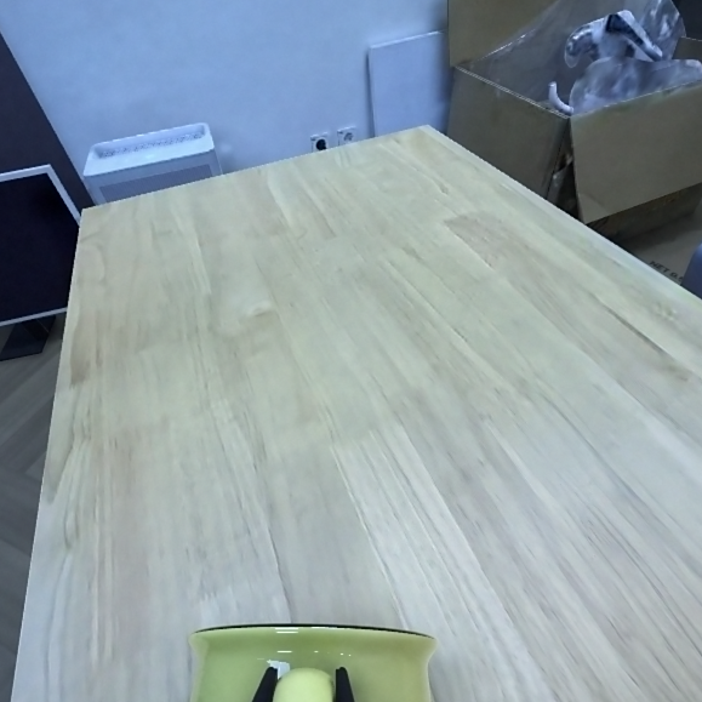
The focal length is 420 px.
In this photo, of pixel (1,429) and pixel (69,578), the more distant one is pixel (1,429).
The straight-line distance between pixel (1,429) and pixel (610,284) is 59.2 inches.
Measured in 3D, the distance from pixel (68,404) to pixel (287,49) is 56.9 inches.
Along the camera's viewing axis, pixel (138,428) is 12.0 inches out.
